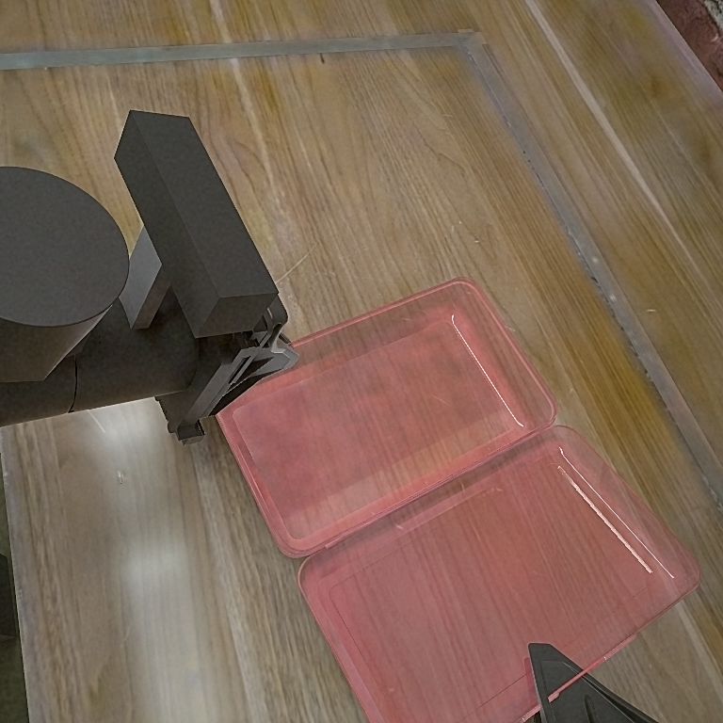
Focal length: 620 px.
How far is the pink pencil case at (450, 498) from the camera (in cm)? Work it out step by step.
Real span ≈ 19.8 cm
Endpoints: (308, 606), (554, 420)
Span in pixels = sqrt((554 - 308)^2 + (606 - 420)^2) = 308 px
Distance = focal length * real span / span in pixels = 620 * 19.8 / 308 = 39.9 cm
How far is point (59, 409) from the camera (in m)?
0.264
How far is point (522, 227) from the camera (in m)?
0.537
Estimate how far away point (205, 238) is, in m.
0.224
